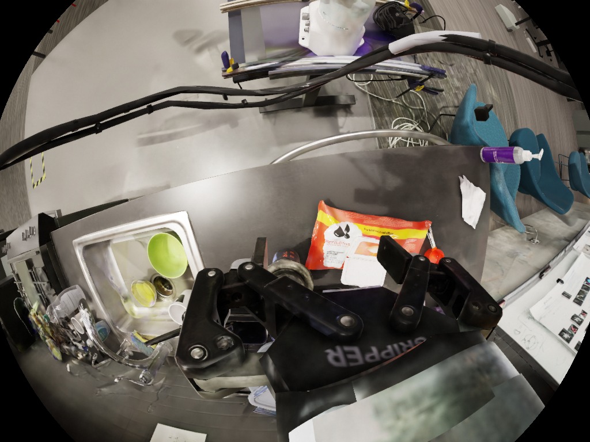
The dark cylindrical container at <287, 262> is located 221 millimetres from the end effector's fingertips.
With the gripper as reference, the curved metal bar at <284, 157> sits to the left.
Along the gripper's own axes, point <403, 243> is offset from the fingertips by 236 millimetres to the right, 127 millimetres down and 220 millimetres forward.
Per the wrist feed, pointing the jaws at the curved metal bar at <284, 157> needs a move up.
